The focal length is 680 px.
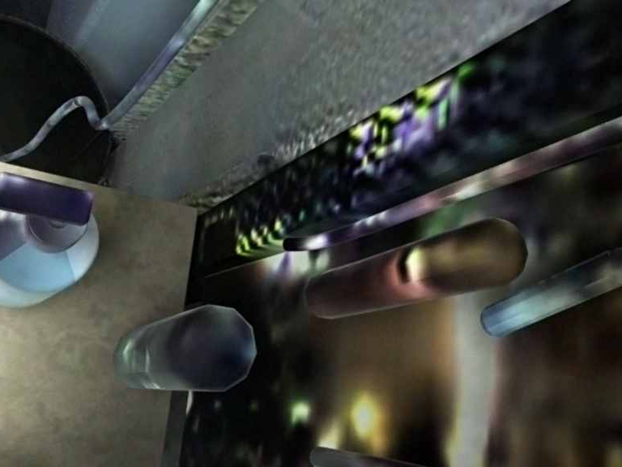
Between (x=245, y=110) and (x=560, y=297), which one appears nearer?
(x=560, y=297)

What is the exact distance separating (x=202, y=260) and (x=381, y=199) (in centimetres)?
17.6

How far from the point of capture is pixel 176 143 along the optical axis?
0.684 m

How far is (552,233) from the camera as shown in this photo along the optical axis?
7.71 inches

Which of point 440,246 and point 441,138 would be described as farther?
point 441,138

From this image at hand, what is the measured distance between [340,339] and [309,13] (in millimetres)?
280

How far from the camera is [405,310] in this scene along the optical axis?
24.6cm

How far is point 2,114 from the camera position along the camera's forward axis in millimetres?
1102

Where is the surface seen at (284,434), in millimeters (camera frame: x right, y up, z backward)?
(-12, -88, -300)

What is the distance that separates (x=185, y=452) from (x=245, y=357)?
0.154 m

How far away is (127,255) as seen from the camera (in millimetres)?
381

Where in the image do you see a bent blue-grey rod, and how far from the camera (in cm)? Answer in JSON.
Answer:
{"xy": [526, 308], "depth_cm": 17.4}

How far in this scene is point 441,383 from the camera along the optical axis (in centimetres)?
22.2

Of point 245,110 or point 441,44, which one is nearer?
point 441,44

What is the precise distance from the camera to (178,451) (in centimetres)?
50.9

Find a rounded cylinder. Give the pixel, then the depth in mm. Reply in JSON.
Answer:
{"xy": [446, 259], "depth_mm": 176}

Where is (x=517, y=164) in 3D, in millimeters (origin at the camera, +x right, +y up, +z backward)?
(56, 19, -182)

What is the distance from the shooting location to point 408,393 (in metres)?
0.235

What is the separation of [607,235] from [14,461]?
11.56 inches
